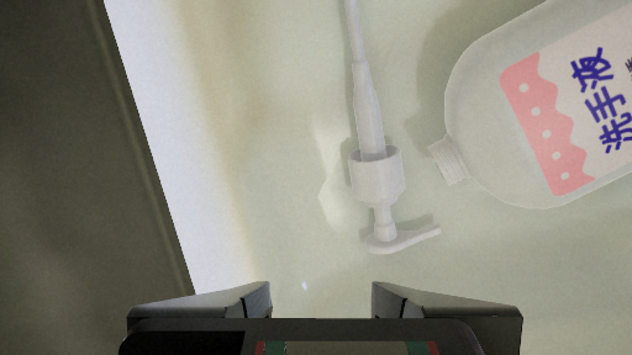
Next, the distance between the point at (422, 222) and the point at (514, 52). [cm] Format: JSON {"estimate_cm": 11.3}
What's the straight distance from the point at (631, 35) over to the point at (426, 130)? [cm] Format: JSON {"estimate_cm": 10.8}
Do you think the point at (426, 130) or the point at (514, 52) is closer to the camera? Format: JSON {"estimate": "point at (514, 52)"}
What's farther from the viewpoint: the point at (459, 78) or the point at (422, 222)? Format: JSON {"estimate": "point at (422, 222)"}
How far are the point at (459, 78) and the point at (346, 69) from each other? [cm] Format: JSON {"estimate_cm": 6.2}
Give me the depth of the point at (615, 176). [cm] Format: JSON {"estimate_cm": 28.5}
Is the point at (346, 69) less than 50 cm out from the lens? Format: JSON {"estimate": true}
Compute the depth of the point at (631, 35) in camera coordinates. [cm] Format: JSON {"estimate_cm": 25.5}
